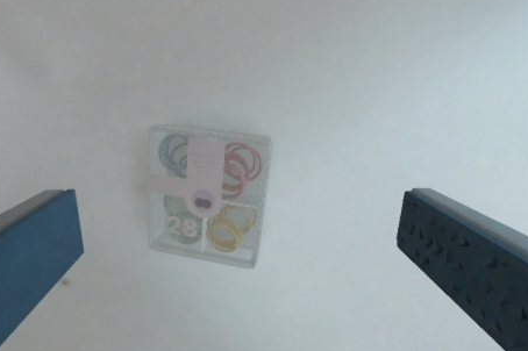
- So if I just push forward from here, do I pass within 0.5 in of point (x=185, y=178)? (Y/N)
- N
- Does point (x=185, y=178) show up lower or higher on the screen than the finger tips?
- Higher
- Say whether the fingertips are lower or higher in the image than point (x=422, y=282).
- Higher
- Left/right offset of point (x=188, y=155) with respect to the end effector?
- Left: 1.0 in
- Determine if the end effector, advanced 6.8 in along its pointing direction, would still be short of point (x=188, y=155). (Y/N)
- N
